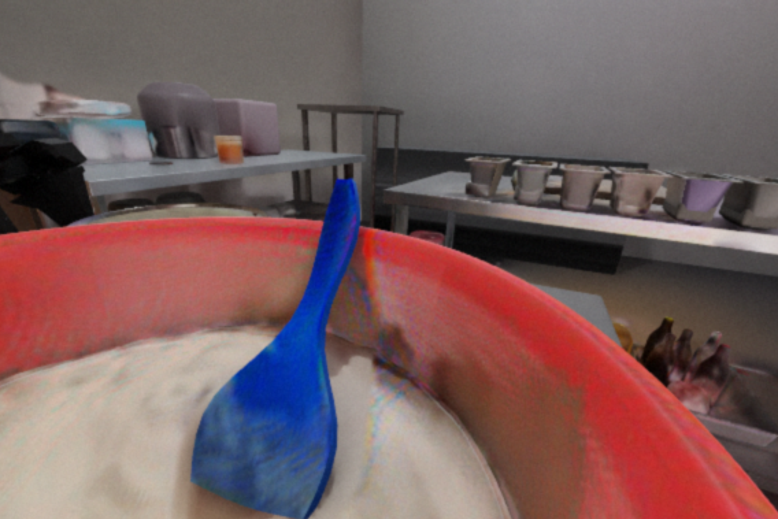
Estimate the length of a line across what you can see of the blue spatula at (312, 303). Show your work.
Actual size ≈ 17.6 cm
Edge pixels: (245, 506), (354, 181)
Size in pixels = √((354 − 245)² + (506 − 181)²) = 343 px
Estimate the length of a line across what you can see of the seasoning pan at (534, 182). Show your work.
Actual size ≈ 11.1 cm
Edge pixels: (534, 161), (534, 205)
Size in pixels = 205 − 161 = 44 px
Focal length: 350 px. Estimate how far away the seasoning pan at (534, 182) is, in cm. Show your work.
Distance from the camera = focal length × actual size ÷ size in pixels = 350 × 11.1 ÷ 44 = 88.3 cm
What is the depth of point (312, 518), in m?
0.129
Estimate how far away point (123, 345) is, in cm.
21.3
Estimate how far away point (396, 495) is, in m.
0.135
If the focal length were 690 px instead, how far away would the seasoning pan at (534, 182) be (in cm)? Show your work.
Distance from the camera = focal length × actual size ÷ size in pixels = 690 × 11.1 ÷ 44 = 174.1 cm
